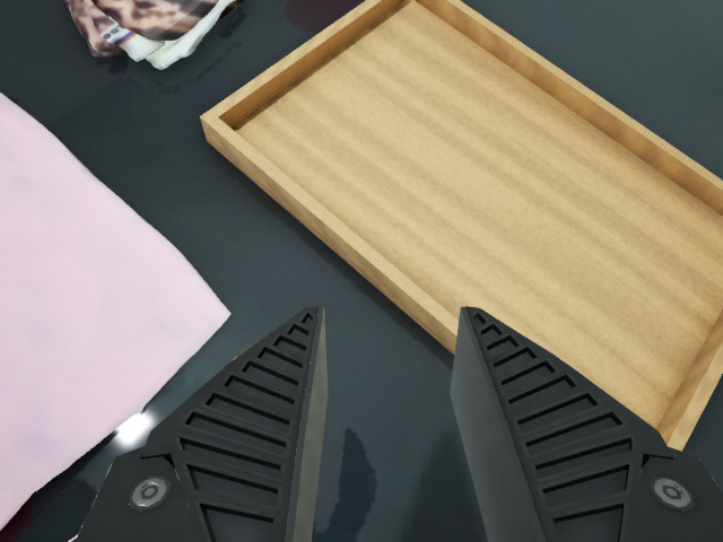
Tell me the distance from the viewpoint to the wooden tray wall near 327,220. (Unit: cm) Just the number.
Answer: 28.3
Is it the surface at 381,396 or the surface at 104,106 that's farther from the camera?
Answer: surface at 104,106
the depth at the surface at 552,123? (Unit: cm) Just the number.
Answer: 35.4
Determine the distance from the surface at 287,453 to the wooden tray wall near 327,220. (Unit: cm) Just the number.
Answer: 21.8
